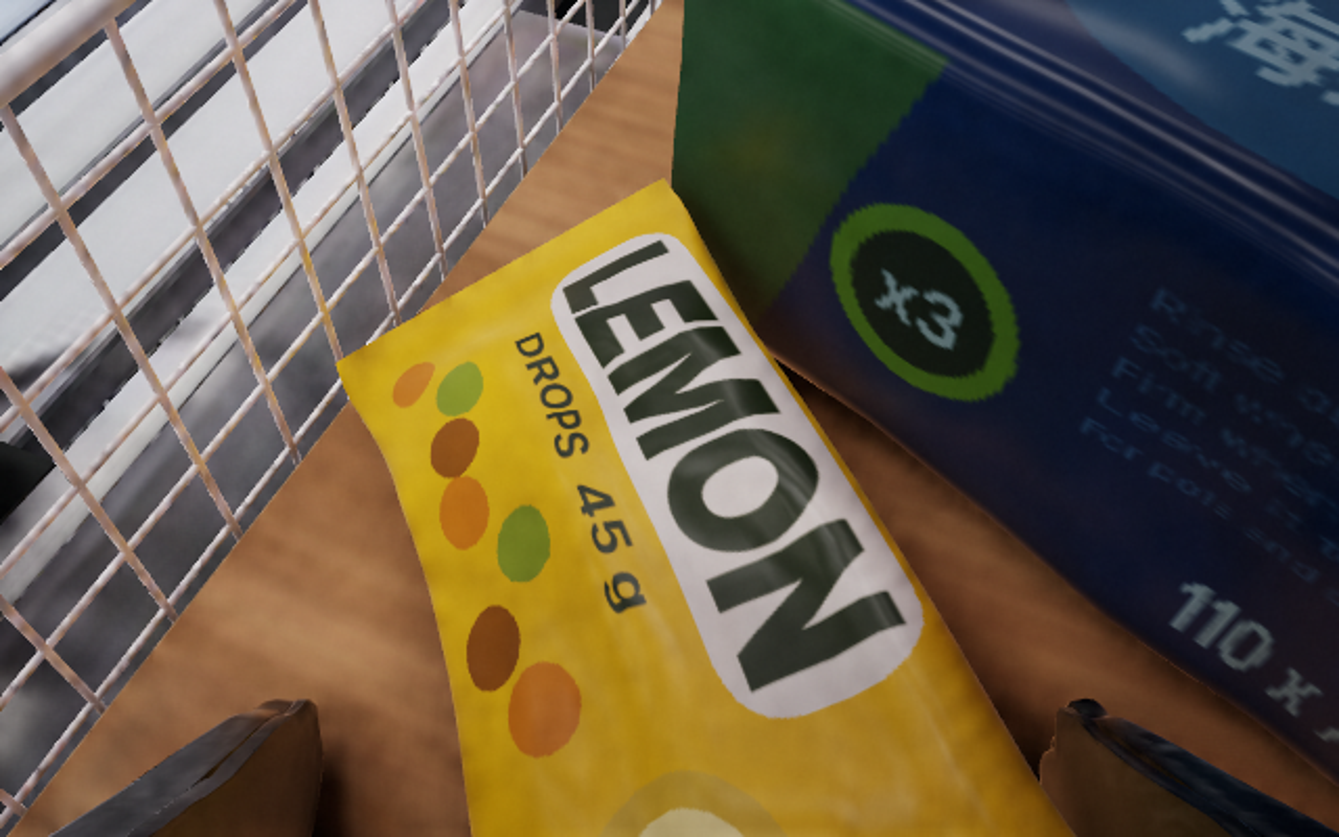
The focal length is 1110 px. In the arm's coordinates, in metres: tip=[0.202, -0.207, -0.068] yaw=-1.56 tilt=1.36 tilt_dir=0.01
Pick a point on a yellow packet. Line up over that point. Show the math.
Yellow packet: at (588, 526)
Where the gripper would land: (691, 726)
Error right in the picture ~ -0.011 m
Error up in the picture ~ 0.010 m
Picture right, in the arm's axes = (cos(yaw), sin(yaw)) = (cos(-1.56), sin(-1.56)) = (0.011, -1.000)
Picture up, in the arm's axes = (-sin(yaw), cos(yaw)) = (1.000, 0.011)
Move = error right * picture right + error up * picture up = -0.011 * (0.011, -1.000) + 0.010 * (1.000, 0.011) = (0.010, 0.011) m
New position = tip + move = (0.202, -0.207) + (0.010, 0.011) = (0.212, -0.196) m
Distance to move = sqrt(0.010**2 + 0.011**2) = 0.015 m
Lined up before the move (within 0.02 m)? 0.015 < 0.02, so yes
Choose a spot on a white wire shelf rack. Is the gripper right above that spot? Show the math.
White wire shelf rack: at (289, 616)
Where the gripper would land: (691, 726)
Error right in the picture ~ -0.050 m
Error up in the picture ~ 0.014 m
Picture right, in the arm's axes = (cos(yaw), sin(yaw)) = (cos(-1.56), sin(-1.56)) = (0.011, -1.000)
Picture up, in the arm's axes = (-sin(yaw), cos(yaw)) = (1.000, 0.011)
Move = error right * picture right + error up * picture up = -0.050 * (0.011, -1.000) + 0.014 * (1.000, 0.011) = (0.013, 0.050) m
New position = tip + move = (0.202, -0.207) + (0.013, 0.050) = (0.215, -0.157) m
Distance to move = sqrt(0.013**2 + 0.050**2) = 0.052 m
Lined up (within 0.02 m)? 0.052 >= 0.02, so no
